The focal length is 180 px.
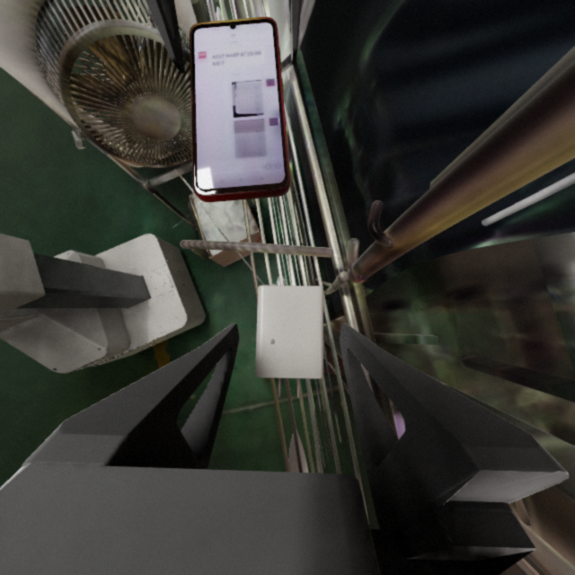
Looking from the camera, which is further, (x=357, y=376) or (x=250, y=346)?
(x=250, y=346)

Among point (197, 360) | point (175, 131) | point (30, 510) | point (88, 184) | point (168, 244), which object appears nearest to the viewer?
point (30, 510)

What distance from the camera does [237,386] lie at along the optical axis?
1019mm

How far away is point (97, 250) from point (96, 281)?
749mm

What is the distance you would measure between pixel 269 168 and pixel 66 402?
1697 mm

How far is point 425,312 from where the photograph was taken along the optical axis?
106.2cm

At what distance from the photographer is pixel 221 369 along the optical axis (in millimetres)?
98

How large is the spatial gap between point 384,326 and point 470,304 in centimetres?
54.2

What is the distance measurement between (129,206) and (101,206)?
0.180m

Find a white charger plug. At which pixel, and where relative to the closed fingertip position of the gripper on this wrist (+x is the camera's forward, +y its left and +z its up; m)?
[297,345], offset (-0.003, -0.006, -0.008)

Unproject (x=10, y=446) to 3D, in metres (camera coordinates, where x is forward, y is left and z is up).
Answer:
(0.988, 1.544, -0.883)

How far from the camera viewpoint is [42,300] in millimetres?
506

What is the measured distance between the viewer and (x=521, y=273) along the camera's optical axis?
108.6cm

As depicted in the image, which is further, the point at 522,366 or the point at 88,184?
the point at 88,184

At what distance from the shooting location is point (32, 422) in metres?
1.001

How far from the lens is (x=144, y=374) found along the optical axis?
1028 millimetres

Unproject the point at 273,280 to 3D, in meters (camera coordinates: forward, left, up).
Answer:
(1.086, 0.085, 0.041)

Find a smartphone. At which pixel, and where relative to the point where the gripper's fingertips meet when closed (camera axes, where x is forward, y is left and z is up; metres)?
(236, 106), offset (0.033, 0.043, 0.180)

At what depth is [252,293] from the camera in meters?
1.078
